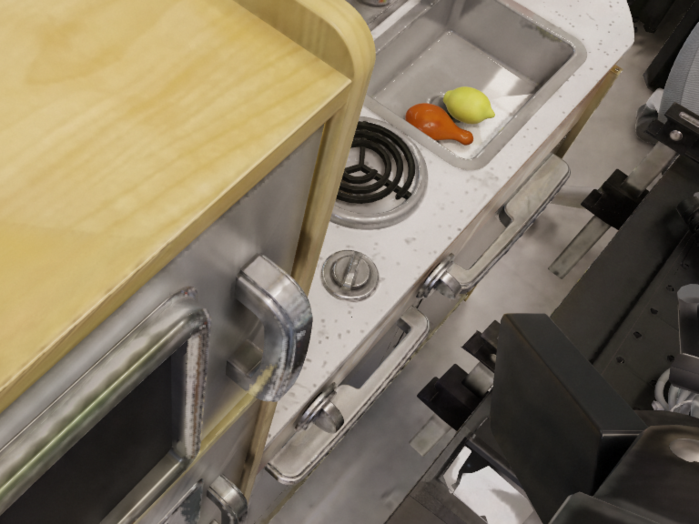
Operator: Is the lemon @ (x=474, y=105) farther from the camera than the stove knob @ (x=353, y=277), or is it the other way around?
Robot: the lemon
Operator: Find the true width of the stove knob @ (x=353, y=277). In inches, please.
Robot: 1.4 inches
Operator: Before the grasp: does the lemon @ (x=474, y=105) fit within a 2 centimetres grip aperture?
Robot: no
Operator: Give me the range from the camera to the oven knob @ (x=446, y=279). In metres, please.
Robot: 0.799 metres
